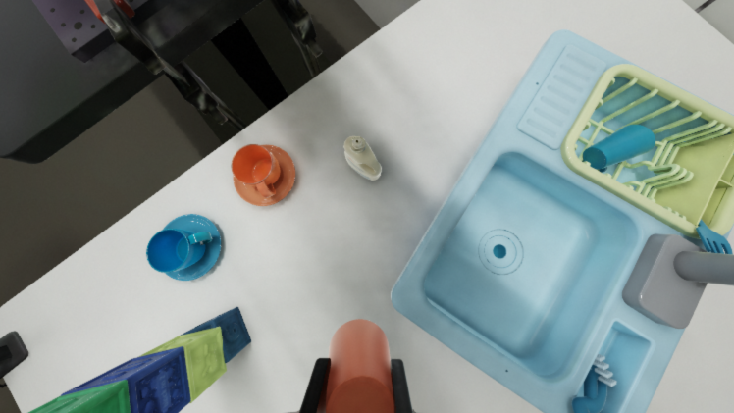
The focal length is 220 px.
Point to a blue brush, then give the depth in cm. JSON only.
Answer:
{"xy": [592, 381], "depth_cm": 21.7}

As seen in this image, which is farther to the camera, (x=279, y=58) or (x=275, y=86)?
(x=279, y=58)

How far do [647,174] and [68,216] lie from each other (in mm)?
1924

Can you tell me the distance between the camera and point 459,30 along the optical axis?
1.231 feet

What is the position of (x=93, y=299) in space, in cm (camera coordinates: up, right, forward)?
(-14.0, -41.1, 33.9)

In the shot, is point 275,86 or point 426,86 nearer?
point 426,86

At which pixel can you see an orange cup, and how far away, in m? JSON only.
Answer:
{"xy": [250, 170], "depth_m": 0.345}

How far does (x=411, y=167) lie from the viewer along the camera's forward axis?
0.347 metres

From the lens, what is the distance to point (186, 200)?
0.354 meters

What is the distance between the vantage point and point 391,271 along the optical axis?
0.328 meters

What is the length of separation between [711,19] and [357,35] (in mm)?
1125

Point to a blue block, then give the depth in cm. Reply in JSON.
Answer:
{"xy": [150, 399], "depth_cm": 18.9}

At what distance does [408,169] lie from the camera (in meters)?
0.347

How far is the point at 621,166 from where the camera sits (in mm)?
290

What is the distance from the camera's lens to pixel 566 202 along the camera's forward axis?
27.7 cm

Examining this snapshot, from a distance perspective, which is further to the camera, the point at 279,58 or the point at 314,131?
the point at 279,58

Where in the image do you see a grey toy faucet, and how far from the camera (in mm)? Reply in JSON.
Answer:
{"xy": [657, 282], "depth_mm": 208}

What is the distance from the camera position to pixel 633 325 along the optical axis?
0.716 ft

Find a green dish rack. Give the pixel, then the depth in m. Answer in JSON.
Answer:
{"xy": [701, 188], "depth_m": 0.234}

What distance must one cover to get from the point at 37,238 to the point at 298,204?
1.576 meters

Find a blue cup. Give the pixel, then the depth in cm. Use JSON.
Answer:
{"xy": [641, 140], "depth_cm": 25.6}

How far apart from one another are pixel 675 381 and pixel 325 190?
0.557 metres

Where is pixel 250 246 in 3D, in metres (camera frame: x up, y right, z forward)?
(-0.061, -0.178, 0.341)
